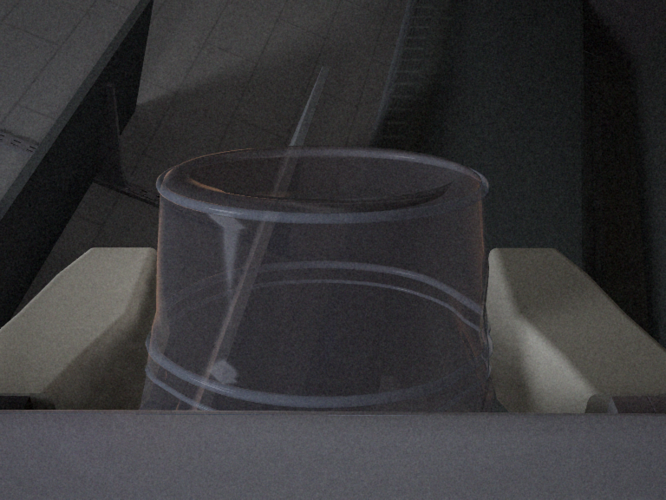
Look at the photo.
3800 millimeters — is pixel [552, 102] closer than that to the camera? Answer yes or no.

yes

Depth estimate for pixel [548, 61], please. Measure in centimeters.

193.5 centimeters or so.

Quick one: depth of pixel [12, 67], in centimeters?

About 154.2 centimeters from the camera.

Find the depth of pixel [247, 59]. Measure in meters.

1.800 meters.

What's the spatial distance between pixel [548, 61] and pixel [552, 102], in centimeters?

Roughly 16.7 centimeters in a straight line.

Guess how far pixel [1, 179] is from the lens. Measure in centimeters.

The camera is 138.1 centimeters from pixel [1, 179].

